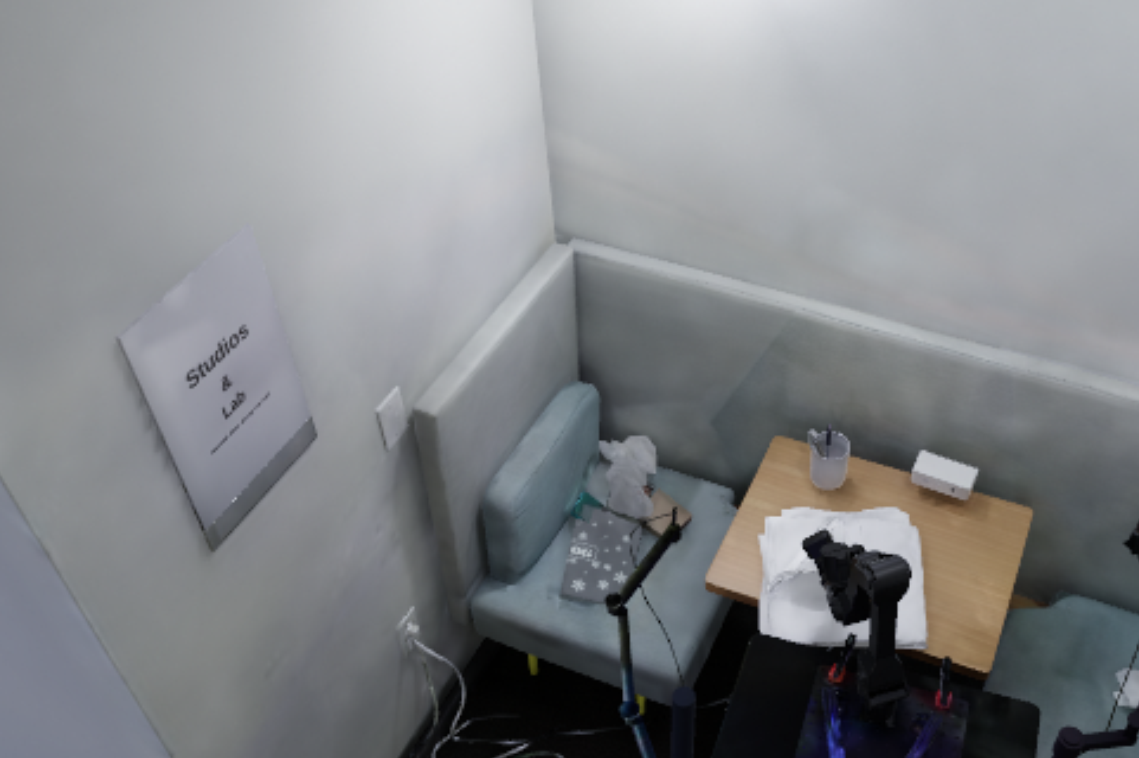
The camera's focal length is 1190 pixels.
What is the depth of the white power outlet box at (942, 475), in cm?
268.2
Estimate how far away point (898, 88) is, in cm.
236.7
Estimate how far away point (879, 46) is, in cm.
232.1
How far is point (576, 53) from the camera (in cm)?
259.3
